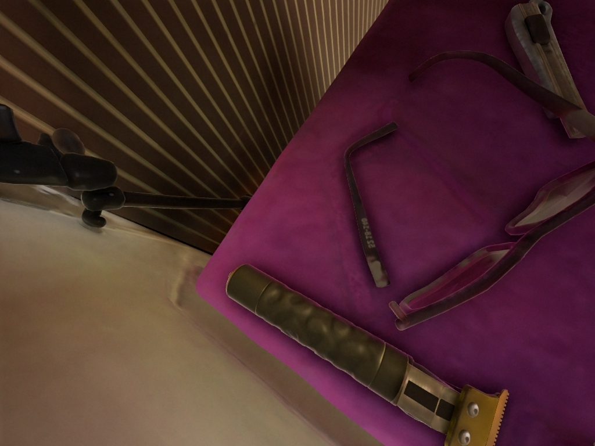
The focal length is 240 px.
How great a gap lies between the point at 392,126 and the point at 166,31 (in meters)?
0.399

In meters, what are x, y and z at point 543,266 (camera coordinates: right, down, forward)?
(0.131, 0.023, 0.126)

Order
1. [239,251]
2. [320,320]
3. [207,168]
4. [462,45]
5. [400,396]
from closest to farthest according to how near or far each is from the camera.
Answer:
[400,396]
[320,320]
[239,251]
[462,45]
[207,168]

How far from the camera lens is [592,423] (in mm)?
103

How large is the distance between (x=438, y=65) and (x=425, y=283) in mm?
170

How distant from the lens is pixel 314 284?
0.482 feet

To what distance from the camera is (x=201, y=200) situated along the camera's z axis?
0.374 metres

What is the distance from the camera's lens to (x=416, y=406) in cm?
9.7

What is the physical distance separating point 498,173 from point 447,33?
13.3 centimetres

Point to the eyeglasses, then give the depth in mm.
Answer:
(414, 306), 113 mm

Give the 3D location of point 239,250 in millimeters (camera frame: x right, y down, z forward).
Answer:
(-41, 19, 165)

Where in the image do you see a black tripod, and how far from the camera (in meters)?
[77,168], 0.226 meters

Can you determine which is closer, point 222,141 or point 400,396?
point 400,396

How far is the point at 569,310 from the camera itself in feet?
0.387

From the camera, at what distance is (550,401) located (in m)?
0.108

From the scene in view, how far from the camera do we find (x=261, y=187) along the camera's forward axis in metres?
0.183

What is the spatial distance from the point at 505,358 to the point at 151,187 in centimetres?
52.6

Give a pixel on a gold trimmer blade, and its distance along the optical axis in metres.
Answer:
(475, 418), 0.097 metres

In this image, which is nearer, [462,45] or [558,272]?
[558,272]

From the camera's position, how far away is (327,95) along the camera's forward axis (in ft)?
0.654
